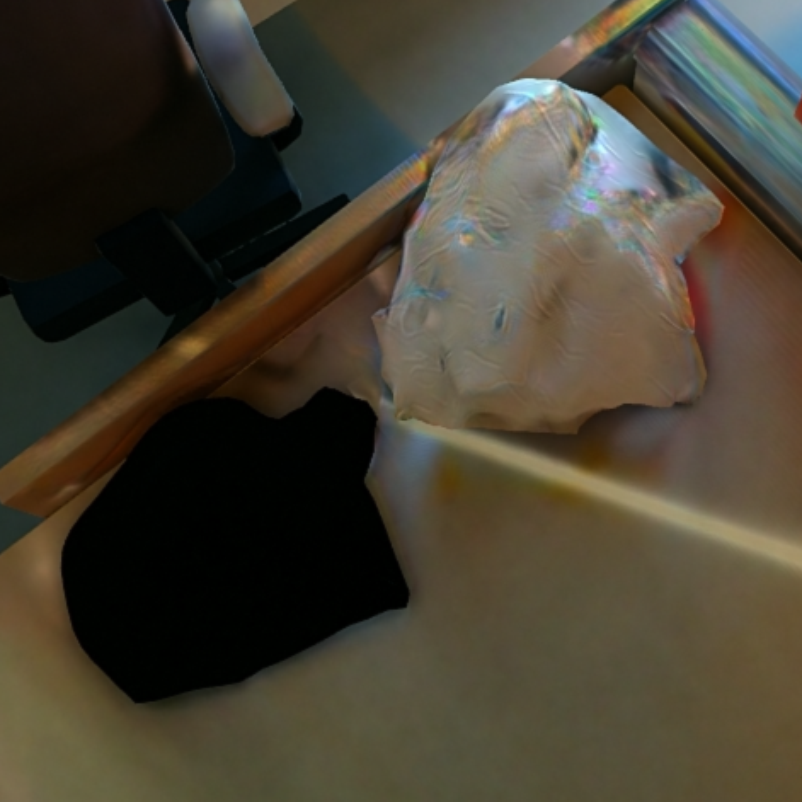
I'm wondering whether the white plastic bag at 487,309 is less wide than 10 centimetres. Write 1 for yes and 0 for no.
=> 0
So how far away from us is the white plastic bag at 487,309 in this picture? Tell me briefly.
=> It's 80.7 centimetres away.
